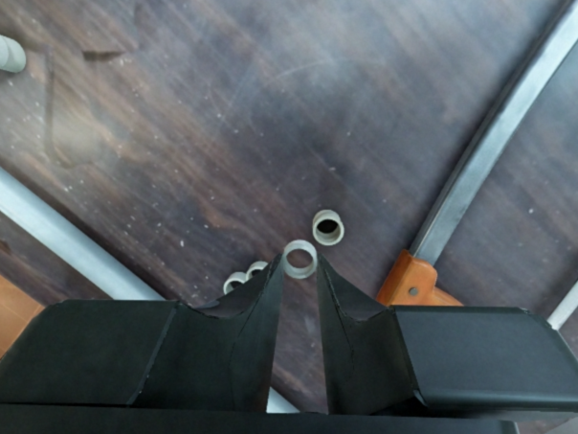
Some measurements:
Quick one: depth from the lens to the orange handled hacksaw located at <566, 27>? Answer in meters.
0.123 meters.
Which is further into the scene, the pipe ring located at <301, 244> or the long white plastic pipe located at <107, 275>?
The long white plastic pipe.
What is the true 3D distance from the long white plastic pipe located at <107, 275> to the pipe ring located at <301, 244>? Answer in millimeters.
161 millimeters.
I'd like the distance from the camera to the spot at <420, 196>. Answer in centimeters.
16.9 centimeters.
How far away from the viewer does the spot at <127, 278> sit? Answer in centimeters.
20.1 centimeters.
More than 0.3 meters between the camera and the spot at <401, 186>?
No.
